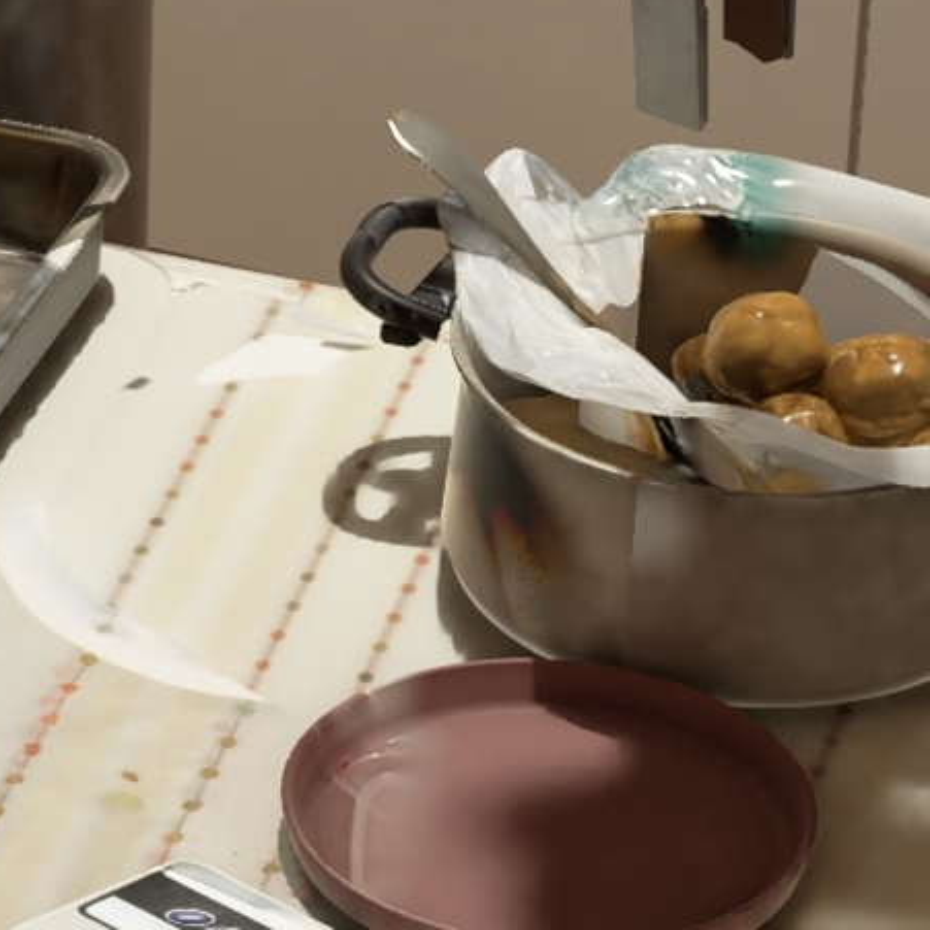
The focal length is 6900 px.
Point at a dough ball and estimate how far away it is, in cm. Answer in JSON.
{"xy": [898, 374], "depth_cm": 248.4}
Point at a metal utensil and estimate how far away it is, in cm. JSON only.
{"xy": [446, 161], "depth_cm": 253.9}
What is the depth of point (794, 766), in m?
2.37
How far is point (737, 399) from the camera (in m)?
2.54
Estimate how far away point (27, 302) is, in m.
2.59
